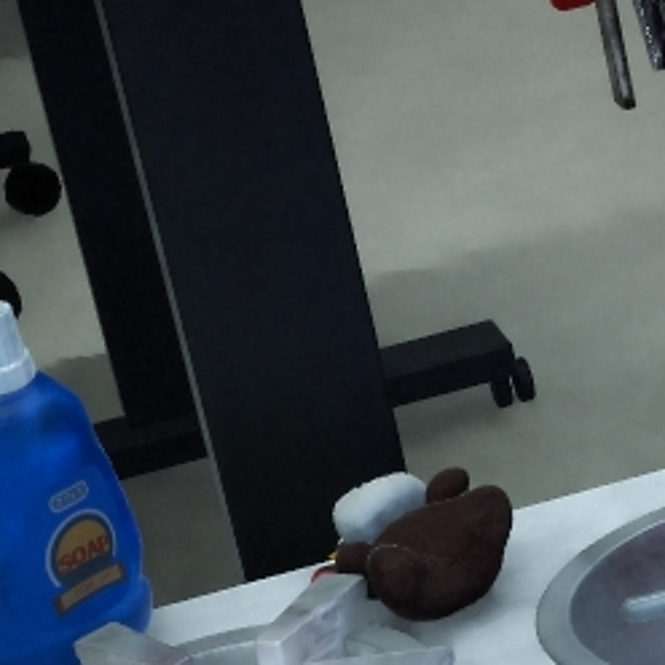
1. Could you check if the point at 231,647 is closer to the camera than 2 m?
Yes
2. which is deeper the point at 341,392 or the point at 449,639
The point at 341,392
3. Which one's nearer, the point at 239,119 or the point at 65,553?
The point at 65,553
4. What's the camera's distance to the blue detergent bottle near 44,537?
0.968 m
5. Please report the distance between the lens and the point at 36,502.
0.965 m
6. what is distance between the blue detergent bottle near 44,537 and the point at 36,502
0.012 m
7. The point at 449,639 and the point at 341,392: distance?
0.310 m
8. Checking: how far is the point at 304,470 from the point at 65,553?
0.305 m
